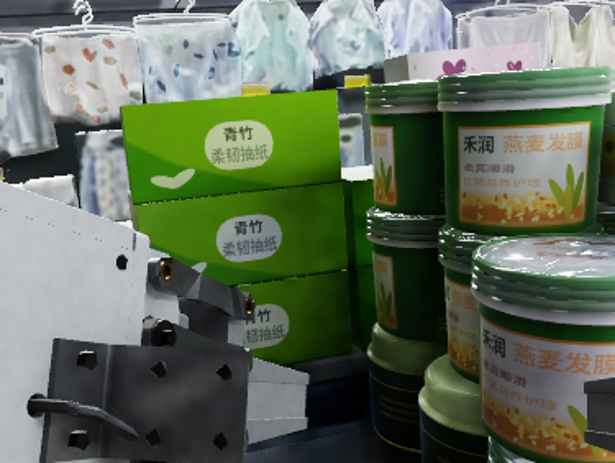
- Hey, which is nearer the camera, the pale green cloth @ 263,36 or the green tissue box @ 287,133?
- the green tissue box
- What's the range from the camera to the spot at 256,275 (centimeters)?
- ~60.3cm
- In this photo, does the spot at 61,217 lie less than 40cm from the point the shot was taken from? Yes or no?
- yes
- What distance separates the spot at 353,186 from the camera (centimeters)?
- ~61.7cm
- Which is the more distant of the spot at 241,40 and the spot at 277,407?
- the spot at 241,40
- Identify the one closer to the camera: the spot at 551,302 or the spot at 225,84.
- the spot at 551,302
